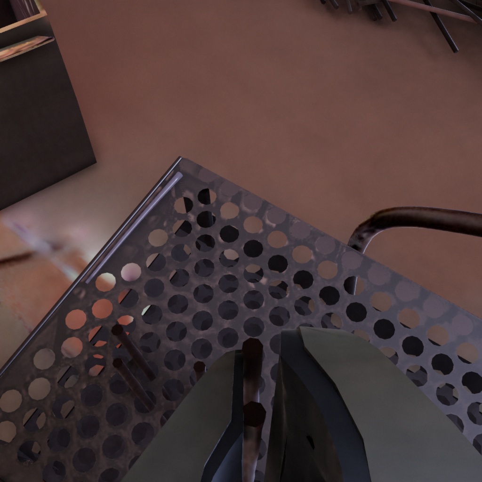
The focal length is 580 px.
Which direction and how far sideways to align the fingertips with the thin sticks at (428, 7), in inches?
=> right: 4.7in
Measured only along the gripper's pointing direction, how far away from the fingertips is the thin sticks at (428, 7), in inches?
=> roughly 12.3in
